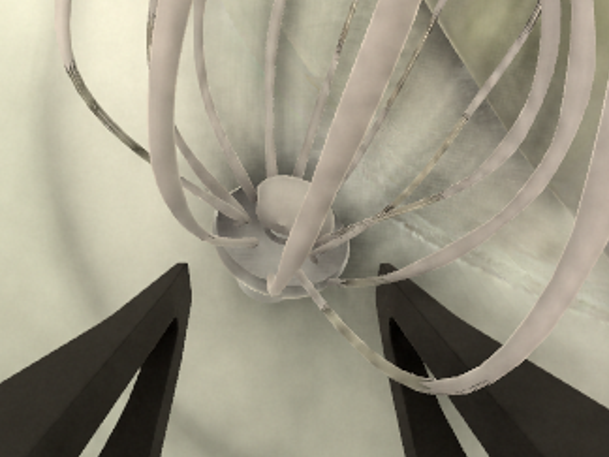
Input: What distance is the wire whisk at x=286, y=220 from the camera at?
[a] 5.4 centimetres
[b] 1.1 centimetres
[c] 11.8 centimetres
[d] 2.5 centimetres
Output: c
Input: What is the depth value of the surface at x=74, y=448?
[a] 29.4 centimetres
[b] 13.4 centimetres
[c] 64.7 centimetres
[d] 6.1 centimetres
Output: d
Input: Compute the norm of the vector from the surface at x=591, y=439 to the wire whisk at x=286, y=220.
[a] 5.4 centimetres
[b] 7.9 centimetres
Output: b
